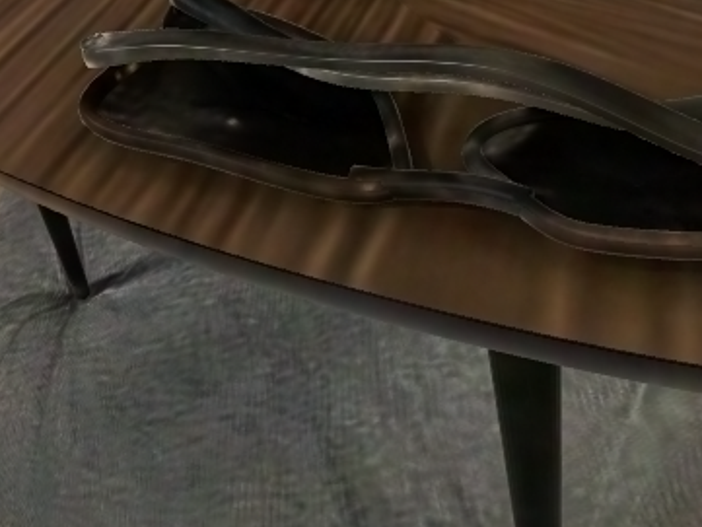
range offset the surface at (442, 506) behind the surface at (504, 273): 43.3 cm.
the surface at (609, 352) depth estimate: 10.9 cm.
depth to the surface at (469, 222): 12.8 cm.
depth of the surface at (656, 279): 11.4 cm.
